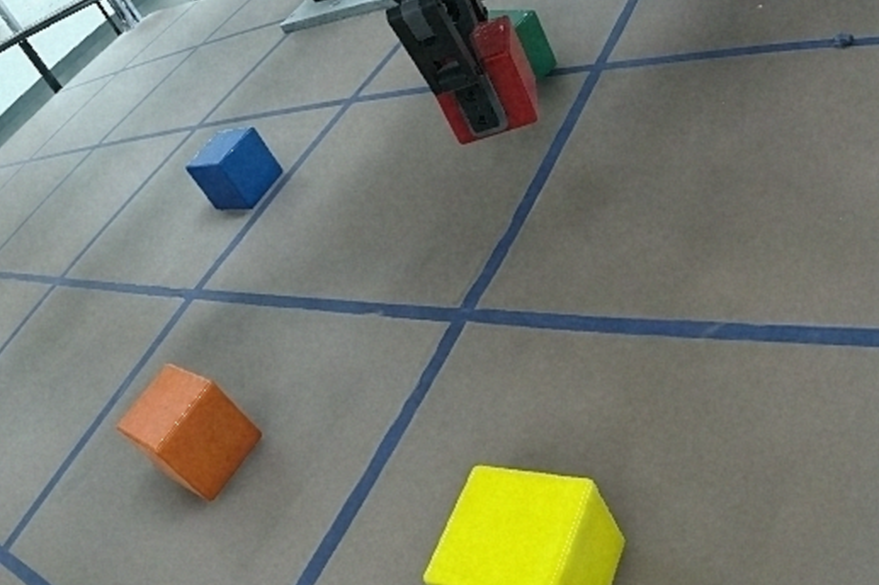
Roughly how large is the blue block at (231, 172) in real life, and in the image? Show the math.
Real size ≈ 6.8 cm
Opposite edges: (207, 197), (263, 142)
Apparent size = √((263 - 207)² + (197 - 142)²) = 78 px
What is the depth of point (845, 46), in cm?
43.4
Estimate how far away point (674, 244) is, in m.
0.388
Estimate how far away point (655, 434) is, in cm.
31.2
